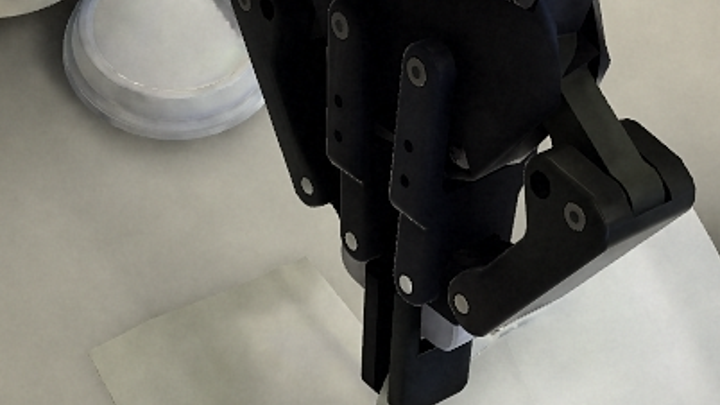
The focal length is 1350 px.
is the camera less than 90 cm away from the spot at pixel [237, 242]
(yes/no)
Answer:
Yes.
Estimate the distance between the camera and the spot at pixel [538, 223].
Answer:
The depth is 26.2 cm.
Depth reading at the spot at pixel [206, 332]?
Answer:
The depth is 50.2 cm.
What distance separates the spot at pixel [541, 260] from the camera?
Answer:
Maybe 26.5 cm.
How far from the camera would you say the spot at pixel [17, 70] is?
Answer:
Roughly 55.6 cm from the viewpoint.
